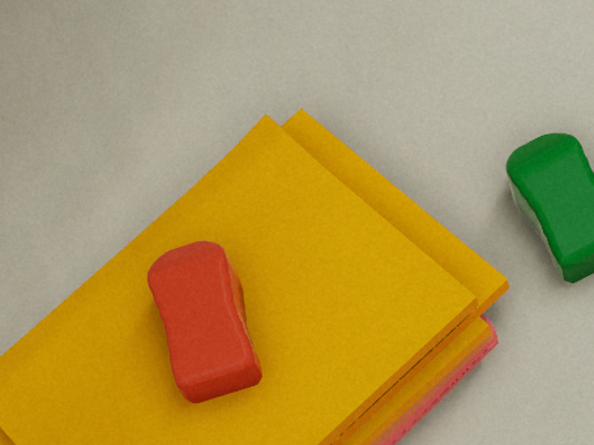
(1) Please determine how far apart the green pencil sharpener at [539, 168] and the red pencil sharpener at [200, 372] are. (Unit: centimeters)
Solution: 10.1
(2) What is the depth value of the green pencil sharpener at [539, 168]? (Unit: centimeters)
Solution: 46.4
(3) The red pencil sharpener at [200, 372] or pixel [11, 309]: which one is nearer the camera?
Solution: red pencil sharpener at [200, 372]
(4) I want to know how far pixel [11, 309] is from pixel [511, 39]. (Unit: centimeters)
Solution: 15.3
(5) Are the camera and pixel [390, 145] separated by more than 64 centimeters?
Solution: no
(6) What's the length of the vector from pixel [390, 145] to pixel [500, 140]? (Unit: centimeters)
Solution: 2.9
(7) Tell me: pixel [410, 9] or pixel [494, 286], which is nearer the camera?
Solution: pixel [494, 286]
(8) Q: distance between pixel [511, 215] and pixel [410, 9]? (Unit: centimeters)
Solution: 7.4
